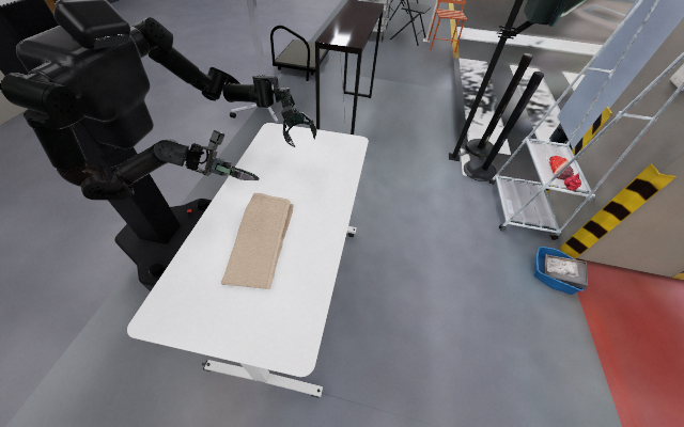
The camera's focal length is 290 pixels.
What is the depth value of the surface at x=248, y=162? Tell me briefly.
Approximately 1.4 m.
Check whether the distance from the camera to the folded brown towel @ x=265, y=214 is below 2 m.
Yes.
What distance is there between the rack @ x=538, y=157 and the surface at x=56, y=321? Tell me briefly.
3.2 m
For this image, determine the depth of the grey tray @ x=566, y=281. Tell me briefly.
The depth is 1.9 m.
